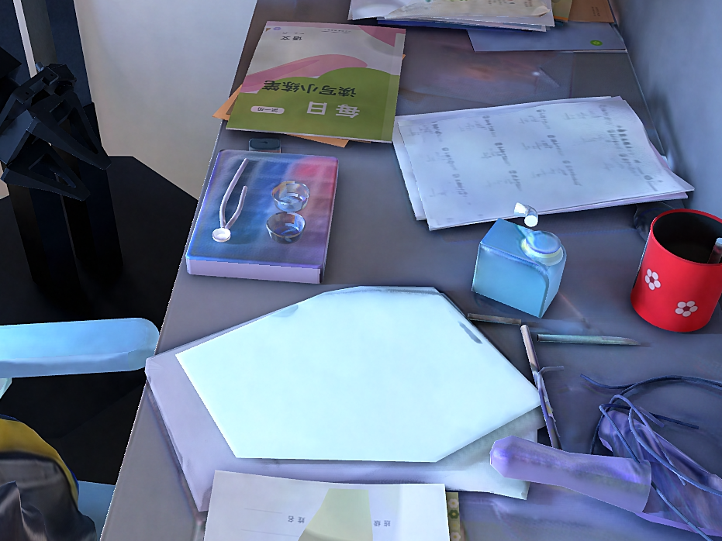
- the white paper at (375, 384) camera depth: 81.4 cm
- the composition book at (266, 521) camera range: 69.1 cm
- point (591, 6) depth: 143.4 cm
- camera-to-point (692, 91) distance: 105.4 cm
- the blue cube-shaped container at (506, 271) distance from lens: 88.9 cm
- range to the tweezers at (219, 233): 94.4 cm
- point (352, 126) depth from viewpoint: 112.6 cm
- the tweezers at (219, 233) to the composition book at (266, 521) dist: 35.1 cm
